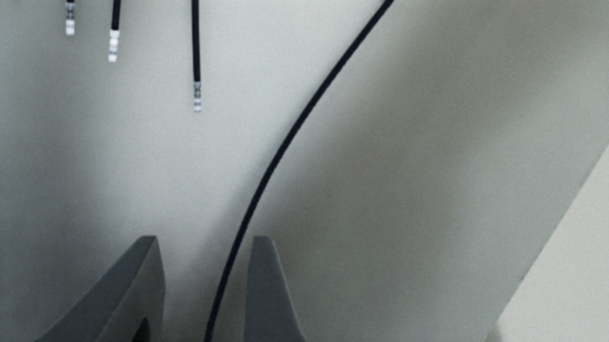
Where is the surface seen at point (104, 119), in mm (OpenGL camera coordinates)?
(-50, 13, -174)

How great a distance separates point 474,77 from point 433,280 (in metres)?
0.054

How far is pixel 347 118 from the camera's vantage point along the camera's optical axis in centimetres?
17.7

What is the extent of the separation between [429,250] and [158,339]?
8.2 cm

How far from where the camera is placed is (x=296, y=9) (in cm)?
17.1

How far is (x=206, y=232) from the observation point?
181 millimetres

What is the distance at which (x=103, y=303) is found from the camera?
0.339ft

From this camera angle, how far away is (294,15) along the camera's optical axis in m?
0.172

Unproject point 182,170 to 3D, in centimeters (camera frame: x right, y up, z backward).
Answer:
(-3.1, 0.0, -17.8)

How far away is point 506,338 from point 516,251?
0.865 meters

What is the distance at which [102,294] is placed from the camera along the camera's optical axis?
4.16 inches

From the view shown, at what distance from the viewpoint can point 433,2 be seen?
0.172 meters

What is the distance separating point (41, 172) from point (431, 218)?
0.328ft

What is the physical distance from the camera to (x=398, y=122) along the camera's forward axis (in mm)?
178
